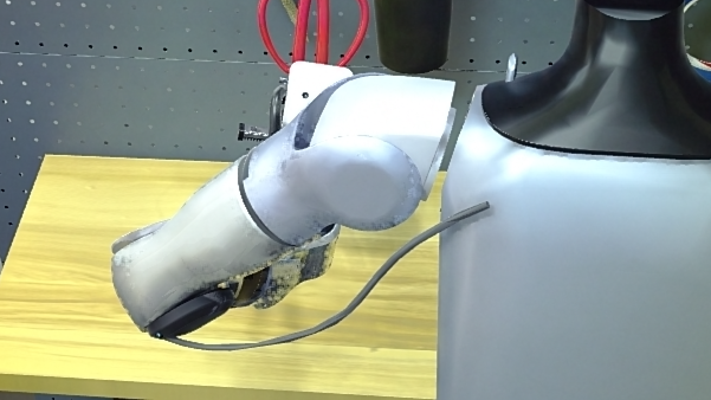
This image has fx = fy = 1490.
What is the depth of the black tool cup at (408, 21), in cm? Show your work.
Real span ~ 6.7 cm
Edge pixels: (375, 23), (451, 20)
Apparent span = sqrt((451 - 375)**2 + (23 - 20)**2) = 76 px
Depth = focal length * real span / apparent span = 1490 * 6.7 / 76 = 131.4 cm
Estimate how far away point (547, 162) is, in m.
0.795
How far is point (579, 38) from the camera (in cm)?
80.0
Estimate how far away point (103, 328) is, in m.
1.377
